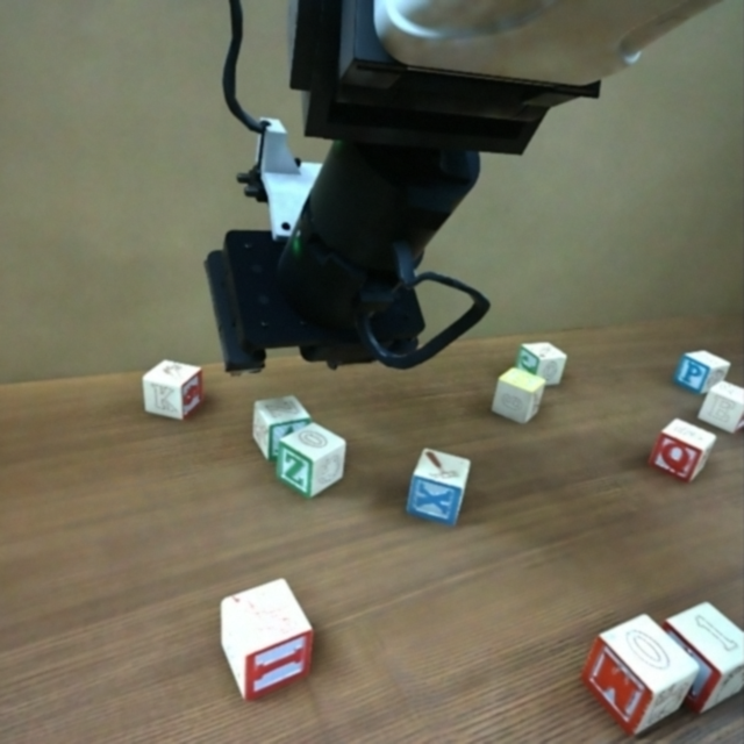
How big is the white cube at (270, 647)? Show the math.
True span: about 4.2 cm
Opposite edges: (248, 590), (285, 683)
Apparent span = sqrt((285 - 248)^2 + (683 - 590)^2) = 100 px
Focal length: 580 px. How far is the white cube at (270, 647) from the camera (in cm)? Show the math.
Distance = focal length * true span / apparent span = 580 * 4.2 / 100 = 24.4 cm
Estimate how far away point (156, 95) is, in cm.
39.7
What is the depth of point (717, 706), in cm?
26.3
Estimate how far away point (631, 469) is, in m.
0.428
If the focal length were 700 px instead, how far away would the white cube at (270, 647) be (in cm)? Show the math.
Distance = focal length * true span / apparent span = 700 * 4.2 / 100 = 29.4 cm
